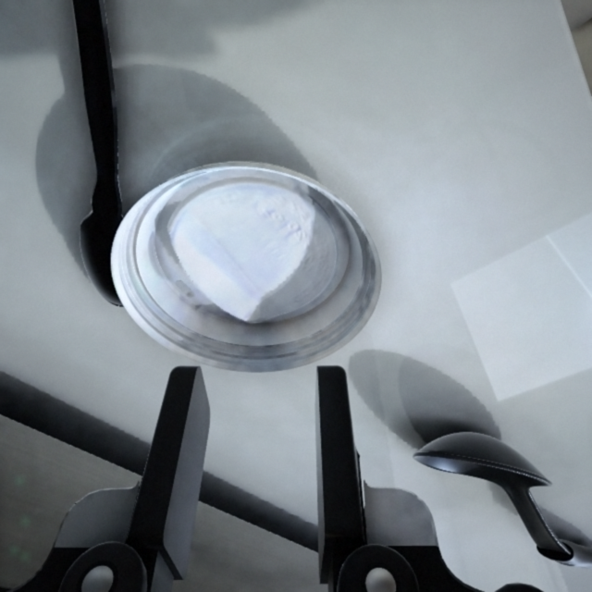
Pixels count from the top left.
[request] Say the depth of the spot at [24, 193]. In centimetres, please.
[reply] 14.9
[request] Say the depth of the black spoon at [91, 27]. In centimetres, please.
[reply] 10.9
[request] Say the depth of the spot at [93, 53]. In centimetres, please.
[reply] 11.3
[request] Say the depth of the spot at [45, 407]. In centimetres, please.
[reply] 23.8
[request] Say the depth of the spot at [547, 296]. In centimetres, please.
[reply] 17.9
